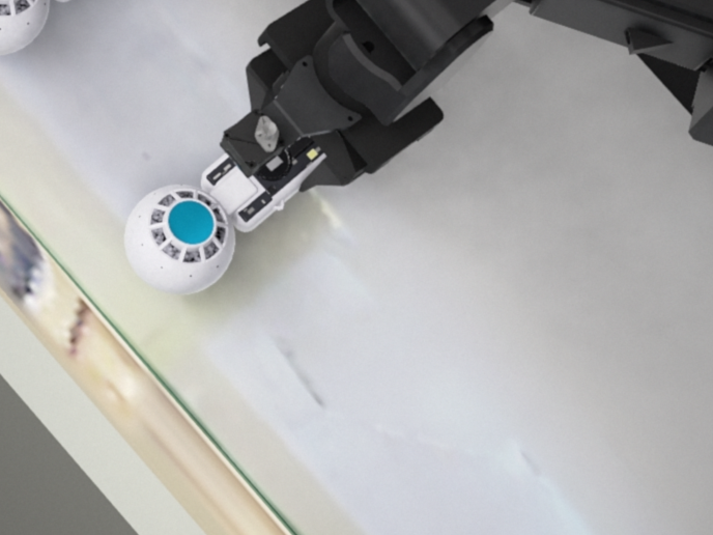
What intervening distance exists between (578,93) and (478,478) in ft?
0.819

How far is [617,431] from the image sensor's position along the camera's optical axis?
1.189 m

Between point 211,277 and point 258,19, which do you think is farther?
point 258,19

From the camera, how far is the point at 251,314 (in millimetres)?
1188

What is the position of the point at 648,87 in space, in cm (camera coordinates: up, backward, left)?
(11.4, -121.1, -18.4)

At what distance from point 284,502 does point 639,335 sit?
24.4 cm

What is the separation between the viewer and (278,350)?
3.892 ft

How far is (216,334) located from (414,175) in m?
0.158

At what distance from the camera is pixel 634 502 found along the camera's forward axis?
118.5cm

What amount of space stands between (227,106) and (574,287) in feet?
0.803

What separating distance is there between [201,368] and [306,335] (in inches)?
2.67

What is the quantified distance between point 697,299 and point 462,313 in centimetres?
14.8

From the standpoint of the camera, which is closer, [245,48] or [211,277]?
[211,277]

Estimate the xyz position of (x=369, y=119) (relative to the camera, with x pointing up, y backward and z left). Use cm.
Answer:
(8.3, -108.3, -0.7)

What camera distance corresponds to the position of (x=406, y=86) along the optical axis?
3.388 ft

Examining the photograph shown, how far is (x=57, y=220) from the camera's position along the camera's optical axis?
118.9 centimetres

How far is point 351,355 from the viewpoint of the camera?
3.897 feet

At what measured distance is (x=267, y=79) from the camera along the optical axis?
43.27 inches

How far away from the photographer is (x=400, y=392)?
46.72 inches

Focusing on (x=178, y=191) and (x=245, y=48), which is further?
(x=245, y=48)

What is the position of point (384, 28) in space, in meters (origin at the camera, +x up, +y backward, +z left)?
(0.127, -1.022, -0.015)
